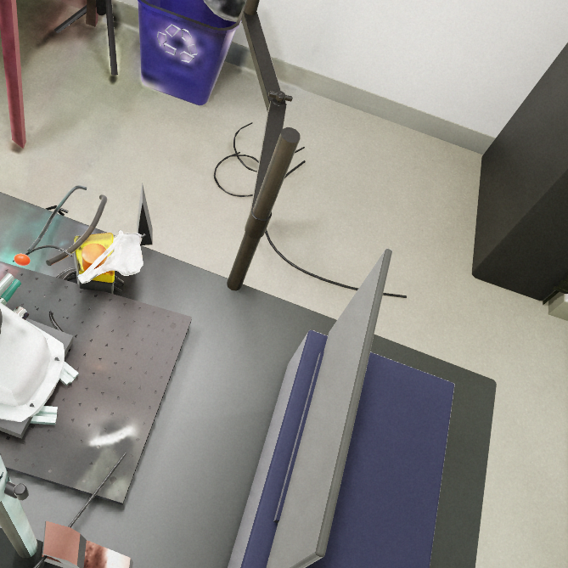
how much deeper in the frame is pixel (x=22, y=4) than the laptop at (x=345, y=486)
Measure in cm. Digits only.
161.5

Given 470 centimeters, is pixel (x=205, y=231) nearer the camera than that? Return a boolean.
True

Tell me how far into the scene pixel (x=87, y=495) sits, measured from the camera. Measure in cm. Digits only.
100.4

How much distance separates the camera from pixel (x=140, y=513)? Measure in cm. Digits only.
101.0

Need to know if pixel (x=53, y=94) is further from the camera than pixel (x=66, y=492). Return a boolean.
True

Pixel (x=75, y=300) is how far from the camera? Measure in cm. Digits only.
113.3

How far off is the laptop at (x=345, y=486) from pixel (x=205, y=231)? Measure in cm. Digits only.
142.1

